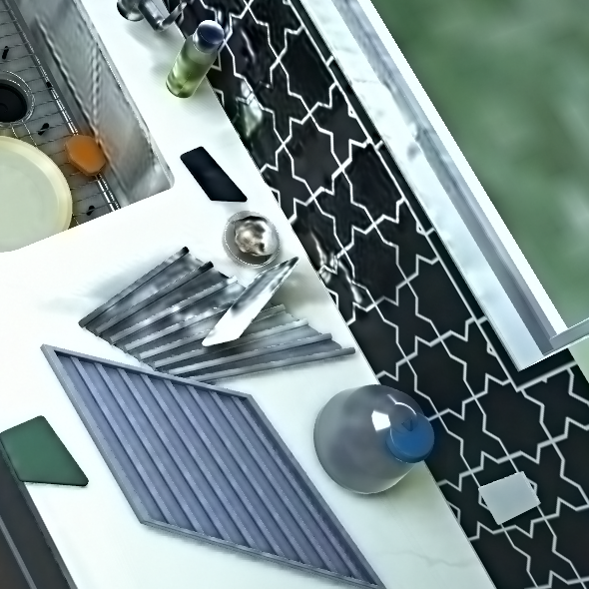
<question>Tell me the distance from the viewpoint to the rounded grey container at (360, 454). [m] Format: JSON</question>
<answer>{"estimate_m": 1.72}</answer>
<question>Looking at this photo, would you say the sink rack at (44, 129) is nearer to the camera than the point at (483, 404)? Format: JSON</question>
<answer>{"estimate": false}</answer>
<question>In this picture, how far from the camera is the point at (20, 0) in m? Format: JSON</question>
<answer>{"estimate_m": 2.12}</answer>
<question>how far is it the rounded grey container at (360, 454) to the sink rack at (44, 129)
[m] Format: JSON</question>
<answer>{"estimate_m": 0.90}</answer>
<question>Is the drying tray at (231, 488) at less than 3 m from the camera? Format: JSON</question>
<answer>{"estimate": true}</answer>
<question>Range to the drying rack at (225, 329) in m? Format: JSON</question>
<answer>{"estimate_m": 1.75}</answer>
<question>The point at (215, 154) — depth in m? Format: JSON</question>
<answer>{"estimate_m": 1.94}</answer>
